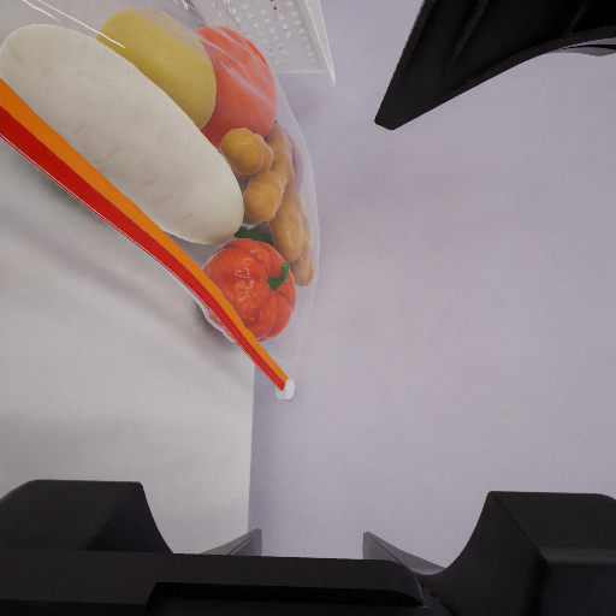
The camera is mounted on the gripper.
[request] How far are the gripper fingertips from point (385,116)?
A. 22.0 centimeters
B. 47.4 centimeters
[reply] A
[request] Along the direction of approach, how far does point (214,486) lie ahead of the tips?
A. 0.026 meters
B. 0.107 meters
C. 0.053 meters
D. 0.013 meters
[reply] C
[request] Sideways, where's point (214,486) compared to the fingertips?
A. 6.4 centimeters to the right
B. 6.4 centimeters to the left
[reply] B
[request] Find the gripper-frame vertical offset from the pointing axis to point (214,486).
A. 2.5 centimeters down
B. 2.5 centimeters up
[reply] A
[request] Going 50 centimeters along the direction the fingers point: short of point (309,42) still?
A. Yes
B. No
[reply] B
